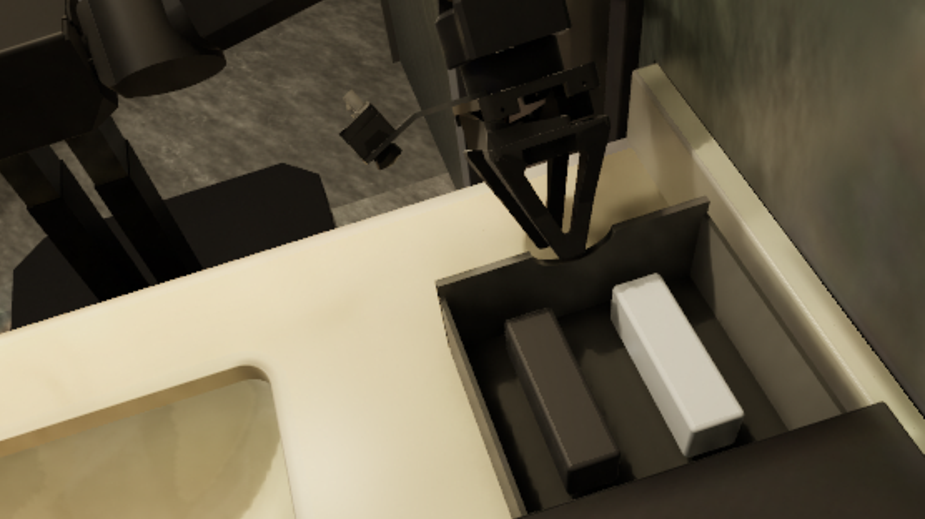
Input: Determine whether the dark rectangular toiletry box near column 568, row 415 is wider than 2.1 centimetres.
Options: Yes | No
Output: Yes
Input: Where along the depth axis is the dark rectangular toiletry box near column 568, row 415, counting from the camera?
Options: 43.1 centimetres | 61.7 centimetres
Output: 43.1 centimetres
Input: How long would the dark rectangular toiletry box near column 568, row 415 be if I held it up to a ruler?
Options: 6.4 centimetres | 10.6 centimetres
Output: 10.6 centimetres
